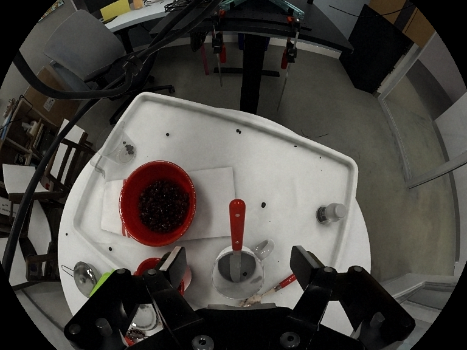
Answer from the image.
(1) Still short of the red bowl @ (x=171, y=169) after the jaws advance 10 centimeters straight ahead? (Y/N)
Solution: Y
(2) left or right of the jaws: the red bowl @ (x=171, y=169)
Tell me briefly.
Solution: The red bowl @ (x=171, y=169) lies to the gripper's left.
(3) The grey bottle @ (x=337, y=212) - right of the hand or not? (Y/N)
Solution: Y
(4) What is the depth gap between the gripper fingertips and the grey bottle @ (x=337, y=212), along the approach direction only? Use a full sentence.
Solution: Measured along the approach axis, the fingertips are short of the grey bottle @ (x=337, y=212) by 13.8 centimeters.
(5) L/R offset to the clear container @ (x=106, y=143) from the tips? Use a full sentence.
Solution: Measured left/right from the fingertips, the clear container @ (x=106, y=143) sits 31.8 centimeters to the left.
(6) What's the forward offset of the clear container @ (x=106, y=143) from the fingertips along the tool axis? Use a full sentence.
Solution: Along where the gripper points, the separation between its tips and the clear container @ (x=106, y=143) is 21.0 centimeters.
